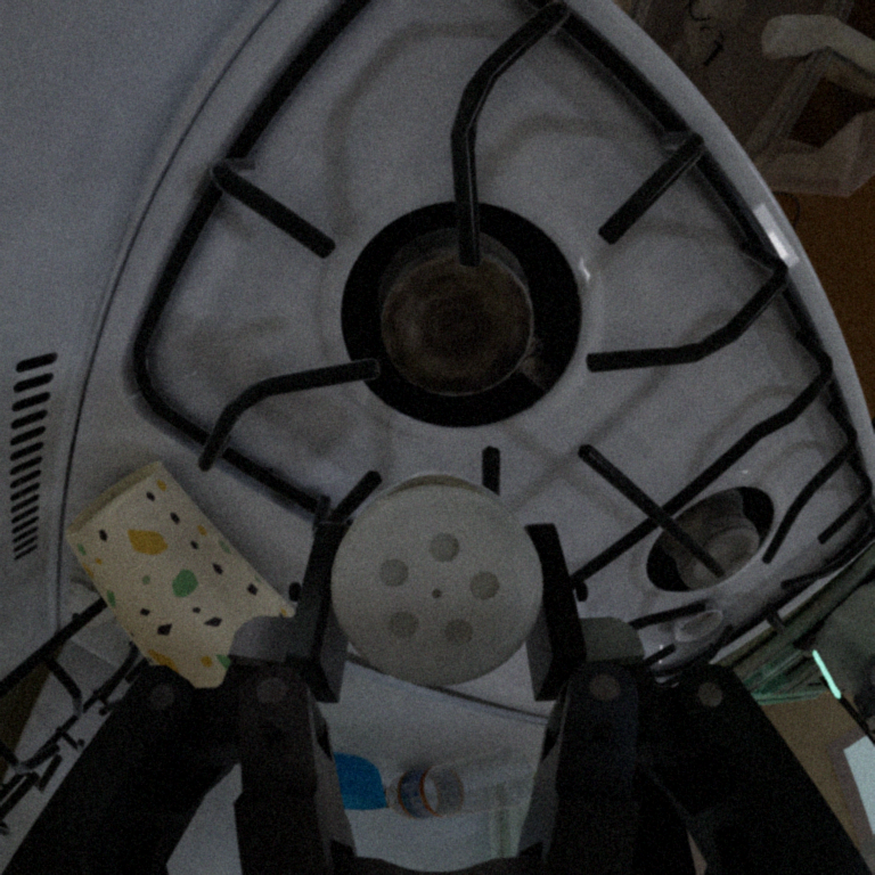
Ignoring sideways offset, the clear plastic bottle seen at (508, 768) is ahead of the fingertips along the approach axis by 37 millimetres.
I need to move sideways to line up with the black stove grate seen at (479, 92), and the move is 11 millimetres to the right.
The arm's lateral step to align the jaws with the clear plastic bottle is 68 millimetres to the right.
The burner cap seen at (485, 330) lies to the gripper's right.
Counting only the direction the gripper points, the black stove grate seen at (479, 92) is ahead of the jaw tips by 55 millimetres.
Seen from the camera, the burner cap seen at (485, 330) lies at a depth of 172 millimetres.
